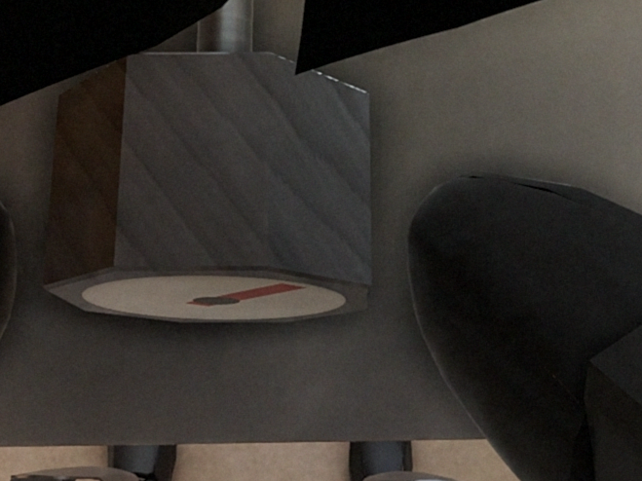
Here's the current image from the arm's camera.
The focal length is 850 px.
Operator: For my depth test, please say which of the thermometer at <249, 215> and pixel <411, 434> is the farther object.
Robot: Pixel <411, 434>.
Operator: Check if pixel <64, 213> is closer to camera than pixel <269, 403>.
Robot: Yep.
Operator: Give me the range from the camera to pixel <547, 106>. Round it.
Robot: 9 cm.
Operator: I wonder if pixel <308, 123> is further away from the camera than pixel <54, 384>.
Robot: Nope.
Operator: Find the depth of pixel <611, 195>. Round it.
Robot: 9 cm.
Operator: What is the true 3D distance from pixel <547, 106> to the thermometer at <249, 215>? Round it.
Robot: 4 cm.
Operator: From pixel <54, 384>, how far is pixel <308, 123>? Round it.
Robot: 4 cm.
